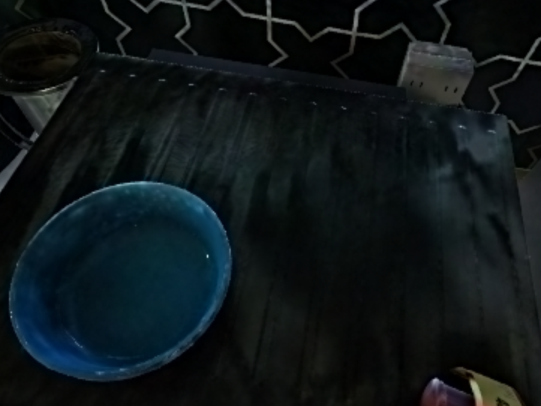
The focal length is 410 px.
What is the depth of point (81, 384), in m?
0.249
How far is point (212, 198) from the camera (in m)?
0.327
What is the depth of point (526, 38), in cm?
48.5
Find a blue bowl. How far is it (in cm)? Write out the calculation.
Location: (74, 310)
Edges: (68, 204), (169, 355)
Span in the image = √((169 − 68)² + (355 − 204)²) = 182 px
Physical span ≈ 11.2 cm
Distance = focal length × physical span ÷ span in the image = 410 × 11.2 ÷ 182 = 25.2 cm
